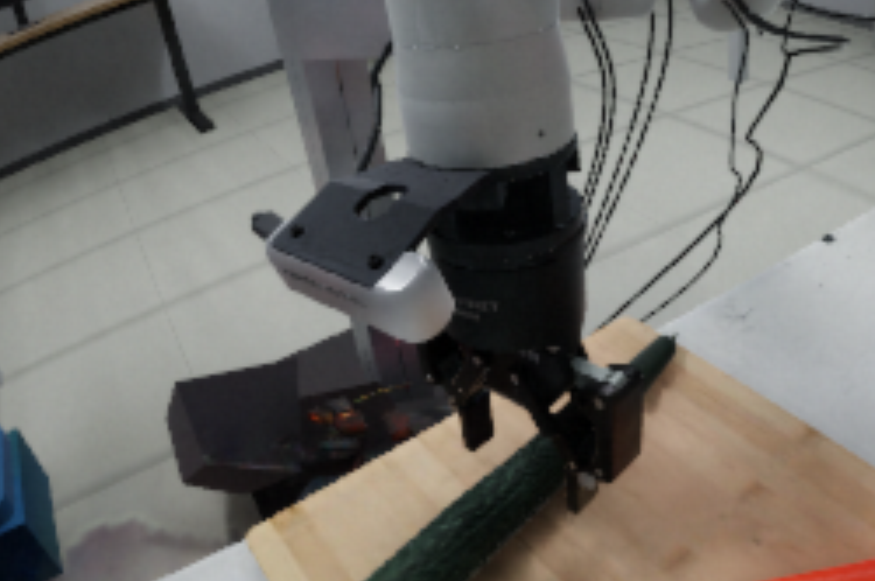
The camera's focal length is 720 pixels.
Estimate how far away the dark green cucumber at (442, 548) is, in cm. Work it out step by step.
Physical size ≈ 3.8 cm
Edges: (423, 526), (468, 577)
Size in the image = sqrt((468 - 423)^2 + (577 - 526)^2) = 68 px
Distance = focal length * physical size / size in the image = 720 * 3.8 / 68 = 40.2 cm
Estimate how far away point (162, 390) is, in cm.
159.1
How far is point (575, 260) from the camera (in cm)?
32.1
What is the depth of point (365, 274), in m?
0.250
